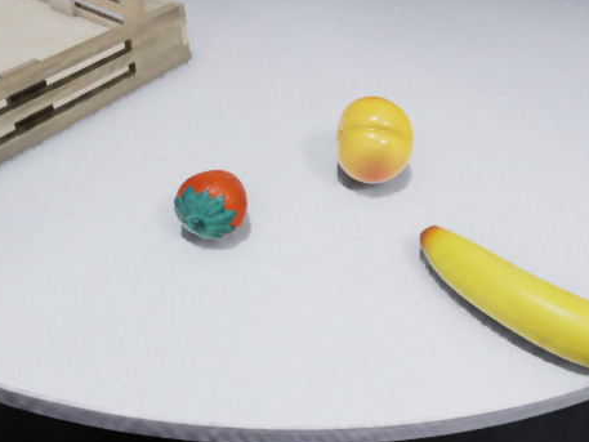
Prompt: What depth would a depth sensor at the camera report for the yellow banana near column 495, row 293?
Response: 34.9 cm.

Prompt: Distance of point column 88, row 201 from the lens?
Response: 45.3 cm.

Prompt: distance the yellow banana near column 495, row 293 and the round fruit near column 388, row 135
Response: 13.5 cm.

Prompt: Camera distance of the round fruit near column 388, row 135?
Response: 42.7 cm.

Prompt: Camera-to-point column 346, row 110 range?
Response: 44.6 cm.

Prompt: Point column 454, row 125 or point column 380, row 282, farther from camera?
Response: Point column 454, row 125.

Prompt: Determine whether point column 473, row 349 is positioned at a distance of less than 20 cm from the camera. Answer yes or no.
Response: No.

Prompt: What's the 3D distance point column 380, row 282 to point column 346, row 110?
Response: 12.8 cm.

